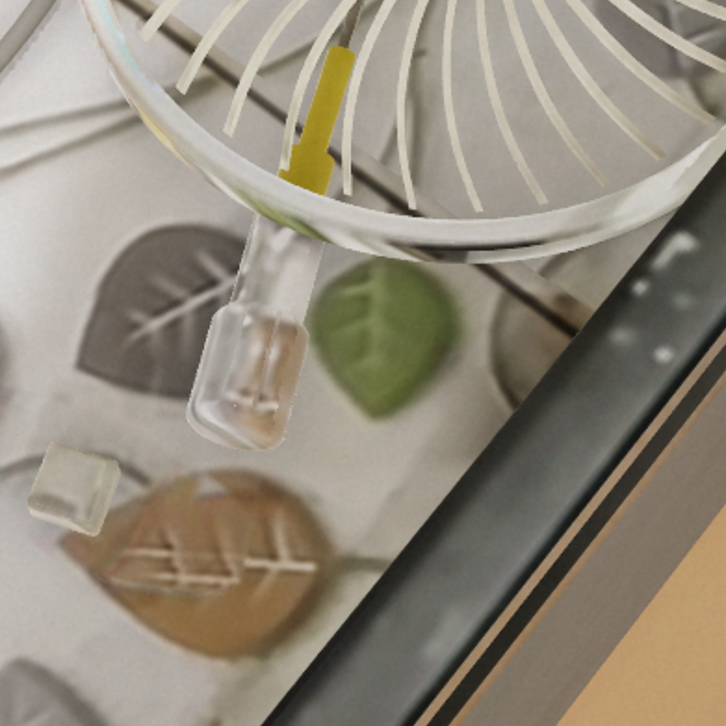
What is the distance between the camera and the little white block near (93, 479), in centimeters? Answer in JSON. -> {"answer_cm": 58.1}
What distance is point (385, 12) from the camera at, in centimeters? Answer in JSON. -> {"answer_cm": 59.3}
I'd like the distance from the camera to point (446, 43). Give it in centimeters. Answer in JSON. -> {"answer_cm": 59.0}
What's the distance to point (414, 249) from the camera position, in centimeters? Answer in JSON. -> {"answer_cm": 58.1}
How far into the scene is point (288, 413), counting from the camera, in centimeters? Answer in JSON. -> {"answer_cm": 58.2}
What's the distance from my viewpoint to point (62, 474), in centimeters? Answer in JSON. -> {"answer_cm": 58.1}
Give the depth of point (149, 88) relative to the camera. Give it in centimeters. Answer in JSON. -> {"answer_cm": 59.5}
